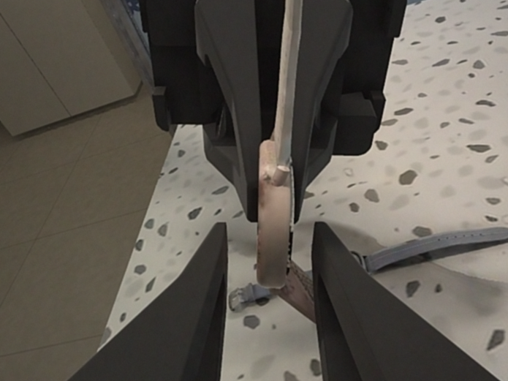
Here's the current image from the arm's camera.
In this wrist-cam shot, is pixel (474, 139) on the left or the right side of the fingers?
Right.
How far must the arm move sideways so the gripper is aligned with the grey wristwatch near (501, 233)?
17.6 centimetres to the right.
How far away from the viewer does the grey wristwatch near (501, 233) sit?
34.1 centimetres.
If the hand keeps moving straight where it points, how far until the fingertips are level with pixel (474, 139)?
27.1 centimetres.
